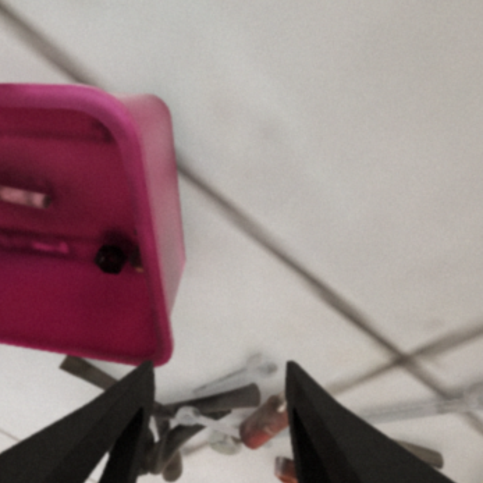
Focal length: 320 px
lateral correction for the small silver wrench at column 252, row 362 = right
horizontal and vertical fingertip correction for the long silver combination wrench at column 479, row 386 (mm; count left and down as positive) = (-162, 72)
fingertip move to the surface at column 216, row 439 (L/R, U/D, F/B) (mm; positive means left and down and forward) = (12, 188, 136)
finger alignment to the surface at column 61, row 194 (mm; use signs: + is left and down) = (97, -50)
fingertip plane to the small silver wrench at column 252, row 362 (mm) = 98
the surface at column 60, row 265 left-right offset from the gripper axis (mm; positive means left) = 111
jaw tips to the long silver combination wrench at column 479, row 386 forward along the gripper's pointing direction (mm) = 74
